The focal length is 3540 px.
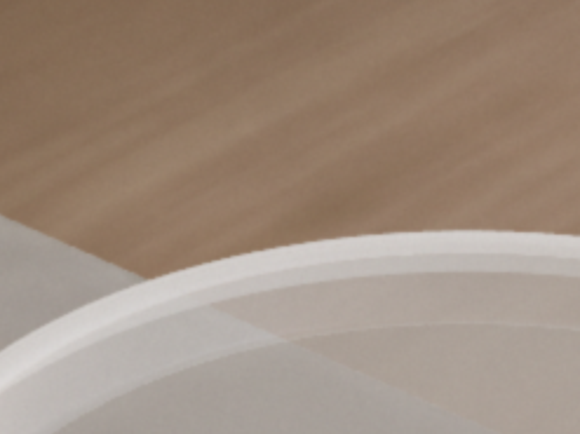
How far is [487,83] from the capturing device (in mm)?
1822

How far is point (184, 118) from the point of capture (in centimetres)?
179.6

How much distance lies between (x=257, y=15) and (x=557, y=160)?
9.15 inches

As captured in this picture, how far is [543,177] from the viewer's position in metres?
1.729

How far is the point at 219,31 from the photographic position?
1.885m

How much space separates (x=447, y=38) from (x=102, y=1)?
7.62 inches

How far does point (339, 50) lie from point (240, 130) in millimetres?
104

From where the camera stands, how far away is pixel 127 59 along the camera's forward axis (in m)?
1.858

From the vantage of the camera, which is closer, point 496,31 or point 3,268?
point 3,268

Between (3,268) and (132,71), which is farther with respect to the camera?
(132,71)

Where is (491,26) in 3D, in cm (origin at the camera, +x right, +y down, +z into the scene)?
(10.7, -10.1, 188.2)

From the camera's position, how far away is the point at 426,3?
6.267 feet

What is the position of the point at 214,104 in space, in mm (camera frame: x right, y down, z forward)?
(-38, -57, 1809)

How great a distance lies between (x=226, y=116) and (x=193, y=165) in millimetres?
56

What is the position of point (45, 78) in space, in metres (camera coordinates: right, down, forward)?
(-0.126, -0.072, 1.840)

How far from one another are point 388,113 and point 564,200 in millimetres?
128

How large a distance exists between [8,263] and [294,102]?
140.7cm

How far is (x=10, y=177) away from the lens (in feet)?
5.721

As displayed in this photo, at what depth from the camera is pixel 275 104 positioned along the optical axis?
5.929 feet

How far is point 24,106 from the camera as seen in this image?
1812 mm
